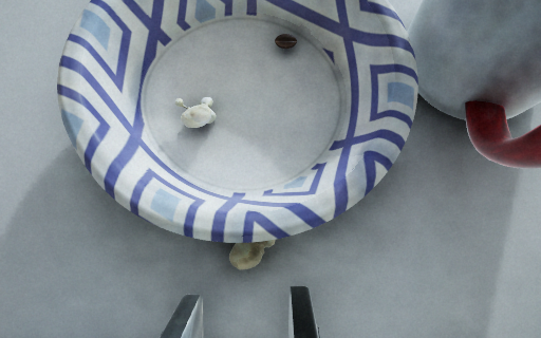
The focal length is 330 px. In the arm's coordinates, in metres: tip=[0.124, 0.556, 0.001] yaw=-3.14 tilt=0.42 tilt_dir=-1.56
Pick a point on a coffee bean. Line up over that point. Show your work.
Coffee bean: at (283, 38)
Where the gripper would land: (251, 305)
Offset right in the picture ≈ 0.016 m
Offset up in the picture ≈ 0.133 m
Picture right, in the arm's axes = (cos(yaw), sin(yaw)) = (cos(-3.14), sin(-3.14)) = (-1.000, -0.002)
Picture up, in the arm's axes = (-sin(yaw), cos(yaw)) = (0.002, -1.000)
Move = offset right × picture right + offset up × picture up = 0.016 × (-1.000, -0.002) + 0.133 × (0.002, -1.000) = (-0.016, -0.133) m
Target = tip + move = (0.124, 0.556) + (-0.016, -0.133) = (0.108, 0.423) m
Distance to move = √((-0.016)² + (-0.133)²) = 0.134 m
Already lined up (within 0.02 m)? 0.134 ≥ 0.02, so no
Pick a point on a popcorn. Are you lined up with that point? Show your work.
Popcorn: at (199, 114)
Where the gripper would land: (251, 305)
Offset right in the picture ≈ -0.025 m
Offset up in the picture ≈ 0.085 m
Picture right, in the arm's axes = (cos(yaw), sin(yaw)) = (cos(-3.14), sin(-3.14)) = (-1.000, -0.002)
Picture up, in the arm's axes = (-sin(yaw), cos(yaw)) = (0.002, -1.000)
Move = offset right × picture right + offset up × picture up = -0.025 × (-1.000, -0.002) + 0.085 × (0.002, -1.000) = (0.025, -0.085) m
Target = tip + move = (0.124, 0.556) + (0.025, -0.085) = (0.149, 0.471) m
Distance to move = √(0.025² + (-0.085)²) = 0.089 m
Lined up (within 0.02 m)? 0.089 ≥ 0.02, so no
